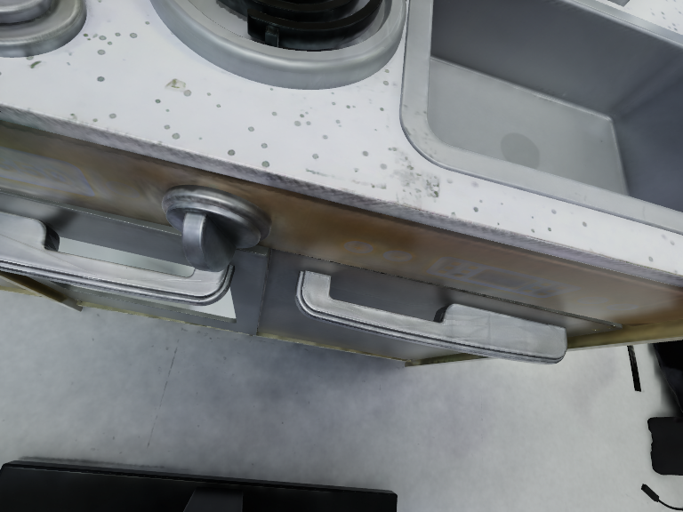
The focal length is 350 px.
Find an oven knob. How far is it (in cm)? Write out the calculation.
Position in the image: (208, 229)
Edges: (182, 248), (230, 211)
Apparent size = √((230 − 182)² + (248 − 211)²) = 61 px
Actual size ≈ 3.0 cm
Depth = focal length × actual size ÷ apparent size = 350 × 3.0 ÷ 61 = 17.2 cm
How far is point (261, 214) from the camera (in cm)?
18.3
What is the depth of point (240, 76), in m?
0.163
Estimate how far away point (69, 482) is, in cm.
50.6
